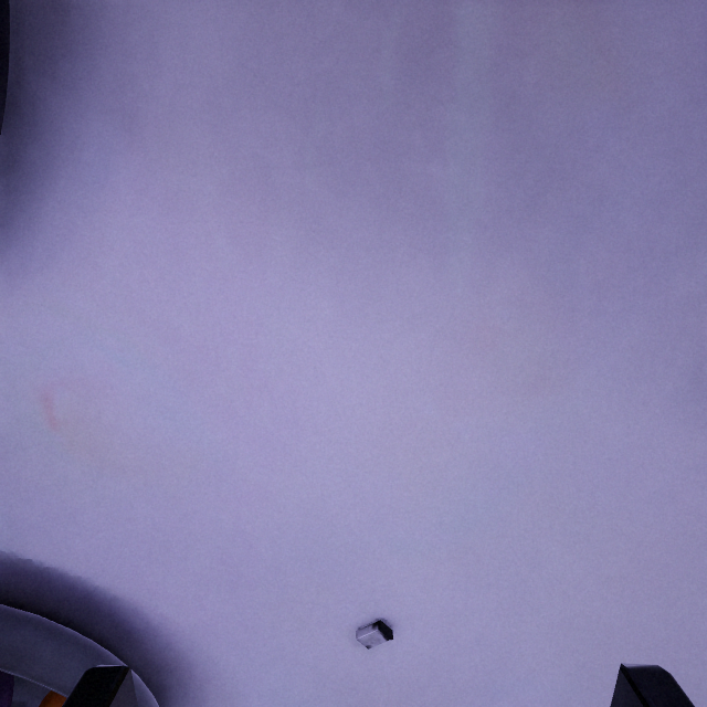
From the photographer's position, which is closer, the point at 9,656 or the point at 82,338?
the point at 82,338

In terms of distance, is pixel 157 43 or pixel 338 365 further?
pixel 338 365

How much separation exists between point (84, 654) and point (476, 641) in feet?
0.716

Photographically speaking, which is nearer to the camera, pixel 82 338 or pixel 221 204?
pixel 221 204

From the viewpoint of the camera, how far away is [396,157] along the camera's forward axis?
12.9 centimetres

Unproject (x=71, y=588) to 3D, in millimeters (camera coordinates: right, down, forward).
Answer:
(-155, 129, 217)

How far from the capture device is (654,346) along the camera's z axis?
15.6cm

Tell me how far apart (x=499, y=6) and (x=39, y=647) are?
0.327 metres

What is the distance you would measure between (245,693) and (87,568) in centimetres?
13.9

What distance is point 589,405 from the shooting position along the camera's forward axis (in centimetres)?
16.8

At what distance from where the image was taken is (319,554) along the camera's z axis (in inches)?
8.08

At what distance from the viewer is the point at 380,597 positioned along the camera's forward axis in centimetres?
21.9

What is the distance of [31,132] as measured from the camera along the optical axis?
0.415ft

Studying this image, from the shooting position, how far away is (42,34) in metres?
0.116

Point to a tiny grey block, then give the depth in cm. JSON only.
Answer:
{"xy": [371, 631], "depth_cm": 22.4}

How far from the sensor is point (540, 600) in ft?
0.721

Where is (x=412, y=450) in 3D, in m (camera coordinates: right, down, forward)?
(0.027, 0.044, 0.178)

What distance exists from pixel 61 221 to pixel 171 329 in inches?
2.00
